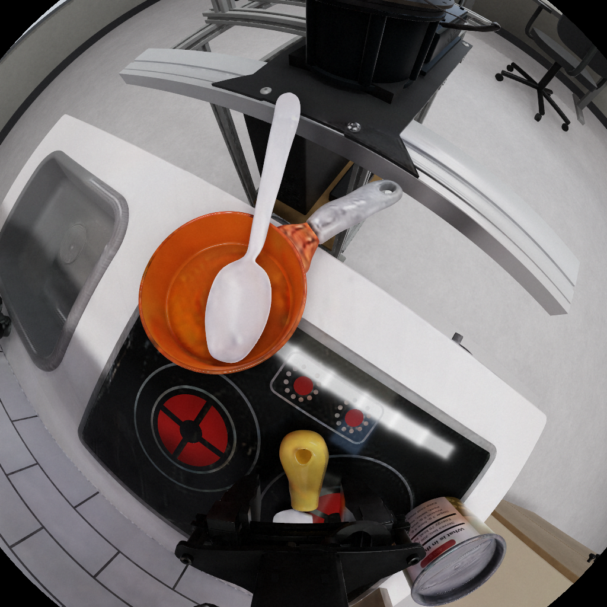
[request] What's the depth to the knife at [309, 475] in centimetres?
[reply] I'd estimate 12.6 centimetres.
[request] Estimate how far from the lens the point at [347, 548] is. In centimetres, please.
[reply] Somewhere near 7.0 centimetres.
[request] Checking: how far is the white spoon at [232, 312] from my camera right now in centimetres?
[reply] About 14.6 centimetres.
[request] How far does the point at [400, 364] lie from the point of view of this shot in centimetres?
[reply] The point at [400, 364] sits about 15.8 centimetres away.
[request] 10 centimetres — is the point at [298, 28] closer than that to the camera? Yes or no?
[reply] no
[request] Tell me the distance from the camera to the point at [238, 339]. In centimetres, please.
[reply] That's 14.3 centimetres.
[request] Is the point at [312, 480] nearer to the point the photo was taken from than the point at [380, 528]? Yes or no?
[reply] no
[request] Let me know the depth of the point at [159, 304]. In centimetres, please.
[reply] I'd say 13.9 centimetres.
